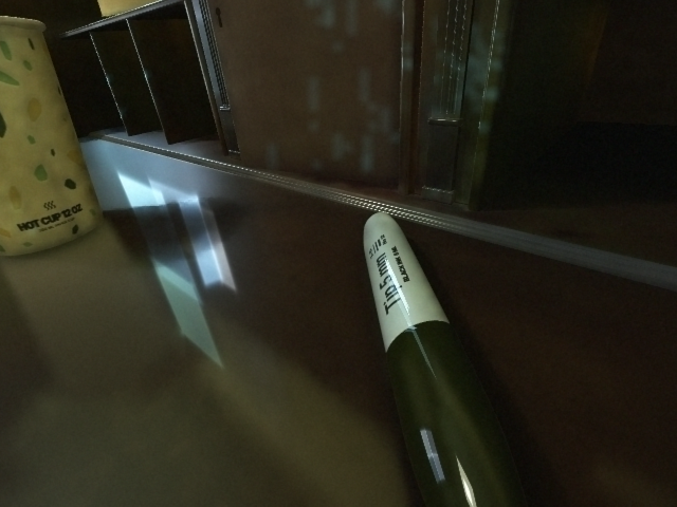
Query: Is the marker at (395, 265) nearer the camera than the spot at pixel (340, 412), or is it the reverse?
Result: spot at pixel (340, 412)
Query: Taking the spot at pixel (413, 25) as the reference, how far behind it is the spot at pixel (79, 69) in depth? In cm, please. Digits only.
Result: 33.1
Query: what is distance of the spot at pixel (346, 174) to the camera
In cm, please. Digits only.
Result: 24.0
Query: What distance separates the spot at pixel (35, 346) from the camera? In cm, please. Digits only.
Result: 12.2
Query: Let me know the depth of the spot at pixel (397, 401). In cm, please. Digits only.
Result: 8.4
